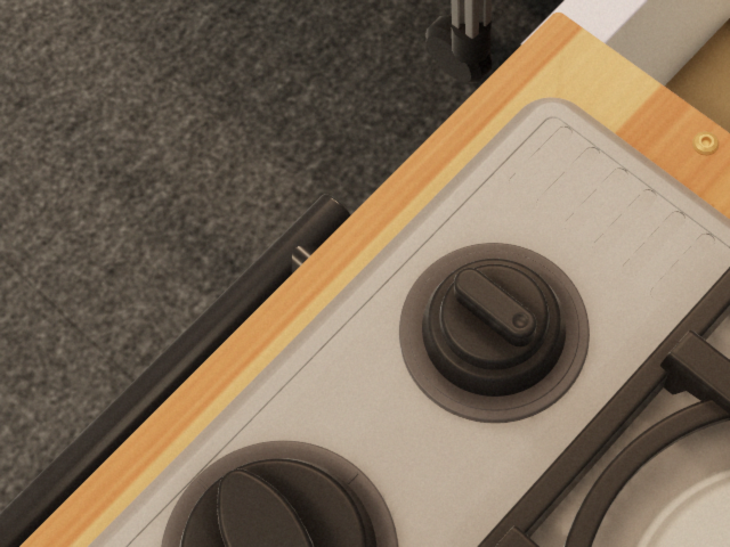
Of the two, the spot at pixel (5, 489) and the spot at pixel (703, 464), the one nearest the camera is the spot at pixel (703, 464).
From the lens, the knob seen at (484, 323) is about 33 centimeters away.
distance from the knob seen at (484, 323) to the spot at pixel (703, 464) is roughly 6 centimeters
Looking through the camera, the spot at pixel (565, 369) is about 34 centimeters away.
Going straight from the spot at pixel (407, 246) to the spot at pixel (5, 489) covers 61 centimeters.
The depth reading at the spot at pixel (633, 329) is 35 centimeters.
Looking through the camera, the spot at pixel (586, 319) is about 35 centimeters away.
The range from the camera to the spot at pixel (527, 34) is 99 centimeters.
